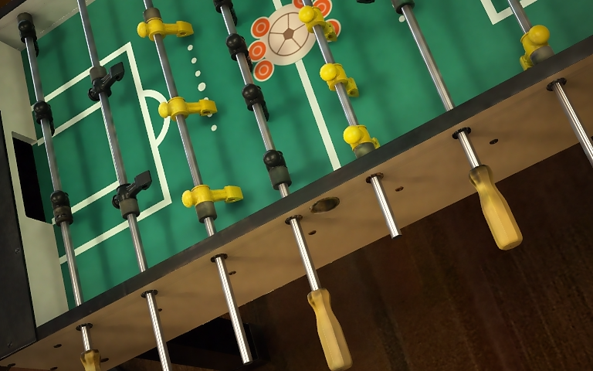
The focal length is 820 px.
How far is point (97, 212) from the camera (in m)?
1.610
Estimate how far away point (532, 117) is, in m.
1.236
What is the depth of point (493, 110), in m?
1.175
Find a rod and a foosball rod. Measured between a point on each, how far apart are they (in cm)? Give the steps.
Rod: pixel (512, 233), depth ≈ 111.9 cm
Foosball rod: pixel (24, 24), depth ≈ 169.9 cm
Offset across the image ≈ 95.0 cm
Depth offset = 169.9 - 111.9 = 58.0 cm
Distance = √(offset across the image² + depth offset²) = √(95.0² + 58.0²) = 111.3 cm
